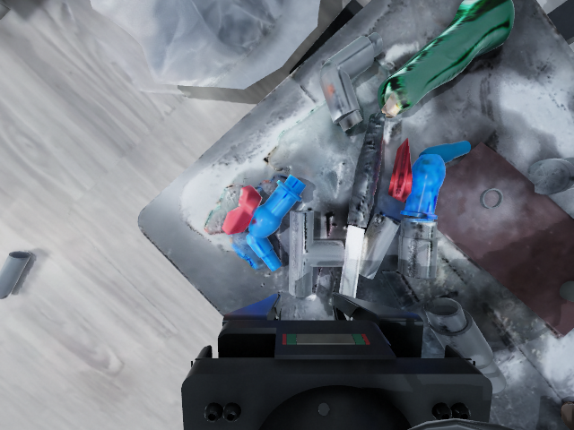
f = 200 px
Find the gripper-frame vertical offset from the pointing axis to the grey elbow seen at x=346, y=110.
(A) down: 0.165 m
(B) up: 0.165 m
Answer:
(B)
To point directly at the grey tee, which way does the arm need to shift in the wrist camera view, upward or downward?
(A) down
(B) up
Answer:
(B)
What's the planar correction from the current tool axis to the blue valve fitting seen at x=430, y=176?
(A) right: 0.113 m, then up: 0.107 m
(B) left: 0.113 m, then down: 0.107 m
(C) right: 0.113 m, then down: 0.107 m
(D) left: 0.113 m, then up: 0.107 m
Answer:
(A)
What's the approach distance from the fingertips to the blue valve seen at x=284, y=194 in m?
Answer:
0.029 m.
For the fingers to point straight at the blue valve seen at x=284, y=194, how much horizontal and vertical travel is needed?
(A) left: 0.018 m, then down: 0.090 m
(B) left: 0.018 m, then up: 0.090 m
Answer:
(B)
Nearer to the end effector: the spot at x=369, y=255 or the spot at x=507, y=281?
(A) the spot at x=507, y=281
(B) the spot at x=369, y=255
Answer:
(B)
